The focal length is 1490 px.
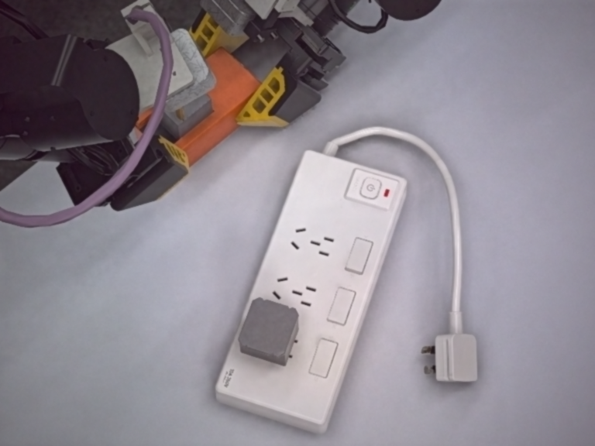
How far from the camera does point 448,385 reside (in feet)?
3.712

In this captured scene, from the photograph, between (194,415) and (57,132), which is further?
(194,415)

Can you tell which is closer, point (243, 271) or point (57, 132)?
point (57, 132)

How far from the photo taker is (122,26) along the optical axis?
6.557 ft

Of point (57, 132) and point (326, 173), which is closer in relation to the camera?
point (57, 132)

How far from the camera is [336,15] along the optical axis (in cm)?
116.9

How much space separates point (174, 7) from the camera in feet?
6.596

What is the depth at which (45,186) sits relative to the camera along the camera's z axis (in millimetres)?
1207

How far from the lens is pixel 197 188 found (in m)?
1.204

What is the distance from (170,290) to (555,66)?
0.375 meters

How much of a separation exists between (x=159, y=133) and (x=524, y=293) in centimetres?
31.6

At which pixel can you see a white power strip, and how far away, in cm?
(342, 236), 115.7 cm

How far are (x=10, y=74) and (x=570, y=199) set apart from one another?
1.634 ft

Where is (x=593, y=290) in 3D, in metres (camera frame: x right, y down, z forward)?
(0.231, 0.053, 1.163)

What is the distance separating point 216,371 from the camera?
113.9 cm

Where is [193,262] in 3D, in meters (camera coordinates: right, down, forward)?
(-0.082, 0.031, 1.177)

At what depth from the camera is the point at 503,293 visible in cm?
116.3

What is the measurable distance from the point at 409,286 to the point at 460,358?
0.083 m
